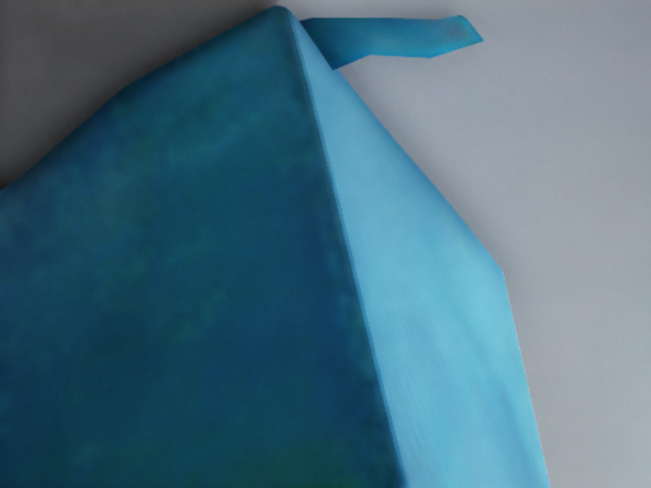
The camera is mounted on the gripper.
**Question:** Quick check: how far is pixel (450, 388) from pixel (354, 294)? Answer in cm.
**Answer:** About 3.2 cm.

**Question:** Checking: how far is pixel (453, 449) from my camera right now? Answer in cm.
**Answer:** About 9.7 cm.

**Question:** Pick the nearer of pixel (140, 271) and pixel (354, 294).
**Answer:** Pixel (354, 294).

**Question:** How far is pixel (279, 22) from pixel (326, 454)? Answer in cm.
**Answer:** About 7.3 cm.

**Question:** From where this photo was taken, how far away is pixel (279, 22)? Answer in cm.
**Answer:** About 12.2 cm.

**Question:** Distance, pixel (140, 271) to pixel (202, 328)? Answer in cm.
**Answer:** About 1.8 cm.

